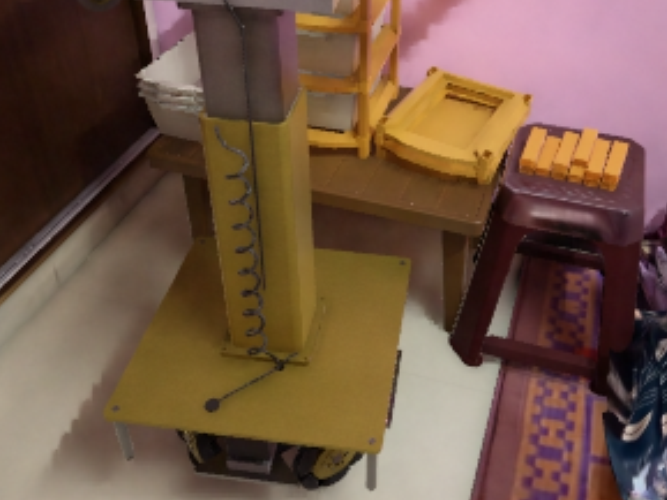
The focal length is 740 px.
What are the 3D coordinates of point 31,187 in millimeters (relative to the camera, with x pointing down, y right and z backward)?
(-159, -746, -1892)

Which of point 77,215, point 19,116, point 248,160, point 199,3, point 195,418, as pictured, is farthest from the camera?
point 77,215

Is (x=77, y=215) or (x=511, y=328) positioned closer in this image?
(x=511, y=328)

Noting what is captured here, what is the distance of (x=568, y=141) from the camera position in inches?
62.62

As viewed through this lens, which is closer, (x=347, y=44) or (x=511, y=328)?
(x=347, y=44)

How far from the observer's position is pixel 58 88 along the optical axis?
189.3 centimetres

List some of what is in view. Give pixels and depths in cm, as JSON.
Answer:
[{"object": "maroon stool", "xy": [626, 203], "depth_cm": 148.4}]

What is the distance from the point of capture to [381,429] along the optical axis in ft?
4.356

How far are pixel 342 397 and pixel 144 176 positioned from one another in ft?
3.967

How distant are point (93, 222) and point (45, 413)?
0.580 m

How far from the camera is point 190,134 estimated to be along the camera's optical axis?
1770 millimetres

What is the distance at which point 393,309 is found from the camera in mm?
1544

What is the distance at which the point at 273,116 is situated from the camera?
3.646ft

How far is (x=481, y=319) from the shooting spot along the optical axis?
171.9 centimetres

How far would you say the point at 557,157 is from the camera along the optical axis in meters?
1.544

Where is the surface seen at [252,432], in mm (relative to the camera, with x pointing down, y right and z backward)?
(314, -137, -1335)

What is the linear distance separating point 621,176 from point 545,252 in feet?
1.578

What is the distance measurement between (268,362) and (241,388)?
3.10 inches
